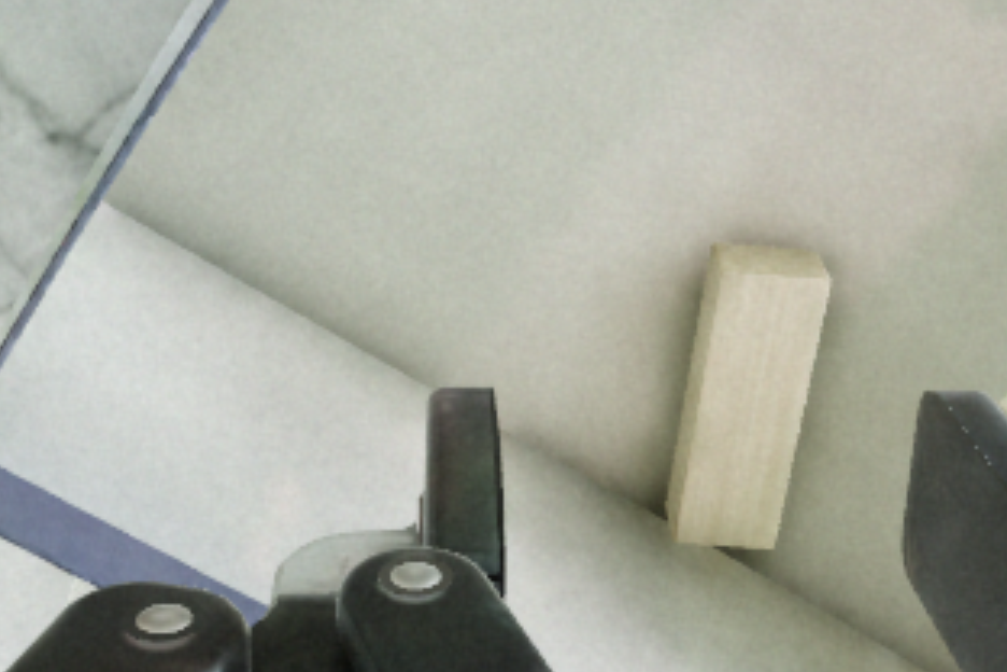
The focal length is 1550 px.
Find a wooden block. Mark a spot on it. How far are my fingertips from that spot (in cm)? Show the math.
Where the fingertips would meet: pixel (698, 459), depth ≈ 16.9 cm
Wooden block: pixel (763, 411), depth ≈ 36.0 cm
Forward = object depth − fingertip depth = 36.0 − 16.9 = 19.1 cm
Right of the fingertips ≈ 3.9 cm
Down from the fingertips ≈ 1.6 cm
Distance = √(forward² + right² + down²) = √(19.1² + 3.9² + 1.6²) = 19.6 cm
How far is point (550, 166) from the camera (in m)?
0.35
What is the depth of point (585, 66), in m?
0.34
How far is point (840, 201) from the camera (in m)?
0.35
